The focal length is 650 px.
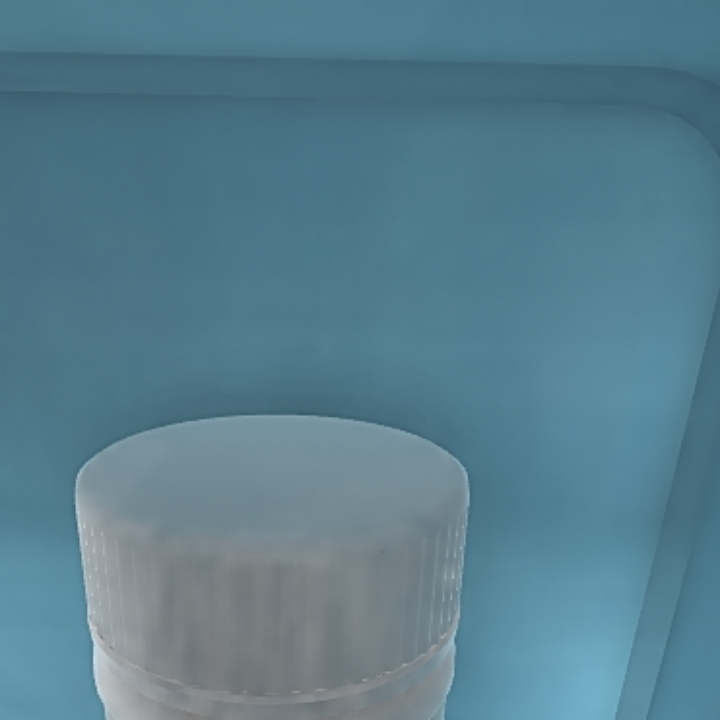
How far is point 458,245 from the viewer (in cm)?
11.0

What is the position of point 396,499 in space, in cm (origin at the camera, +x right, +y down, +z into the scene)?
(0.3, 1.4, 6.1)

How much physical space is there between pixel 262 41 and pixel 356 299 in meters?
0.04

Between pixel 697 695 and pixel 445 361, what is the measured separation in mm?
73

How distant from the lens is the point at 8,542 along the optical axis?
0.365ft

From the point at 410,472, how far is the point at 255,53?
0.06 metres

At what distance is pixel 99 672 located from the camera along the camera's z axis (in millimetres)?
64

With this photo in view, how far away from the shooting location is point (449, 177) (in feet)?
0.36

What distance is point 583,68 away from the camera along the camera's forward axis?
105 mm

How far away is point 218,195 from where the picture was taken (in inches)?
4.19

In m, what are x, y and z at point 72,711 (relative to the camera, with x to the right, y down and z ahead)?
(-0.059, 0.072, 0.117)

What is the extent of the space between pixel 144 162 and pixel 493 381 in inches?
2.55

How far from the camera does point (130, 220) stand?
0.11 m

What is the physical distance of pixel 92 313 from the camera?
0.352ft

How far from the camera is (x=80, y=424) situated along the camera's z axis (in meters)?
0.11

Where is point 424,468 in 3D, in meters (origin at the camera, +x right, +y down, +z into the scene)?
(0.007, 0.012, 0.071)
